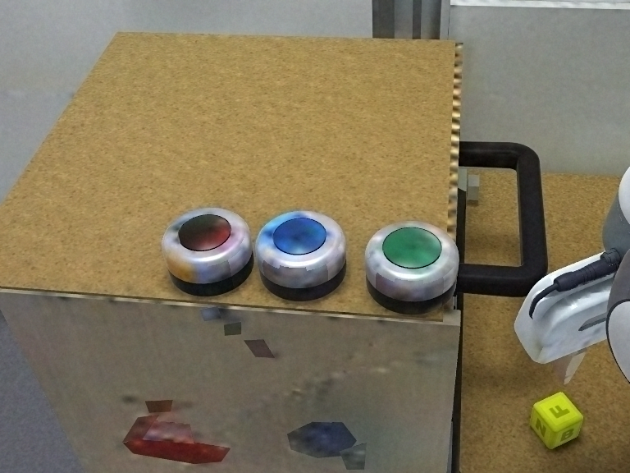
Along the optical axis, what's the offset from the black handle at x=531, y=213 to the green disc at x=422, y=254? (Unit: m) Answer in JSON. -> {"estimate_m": -0.166}
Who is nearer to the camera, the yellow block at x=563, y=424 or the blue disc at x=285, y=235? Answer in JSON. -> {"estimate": "blue disc"}
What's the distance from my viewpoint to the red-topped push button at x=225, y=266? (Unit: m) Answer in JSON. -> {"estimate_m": 0.591}
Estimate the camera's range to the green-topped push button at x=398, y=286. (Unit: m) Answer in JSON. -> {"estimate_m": 0.561}
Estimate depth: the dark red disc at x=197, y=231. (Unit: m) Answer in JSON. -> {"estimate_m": 0.606}
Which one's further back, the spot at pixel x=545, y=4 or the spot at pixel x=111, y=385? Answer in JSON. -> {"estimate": "spot at pixel x=545, y=4"}
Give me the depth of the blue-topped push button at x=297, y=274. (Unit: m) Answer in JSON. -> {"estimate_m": 0.577}
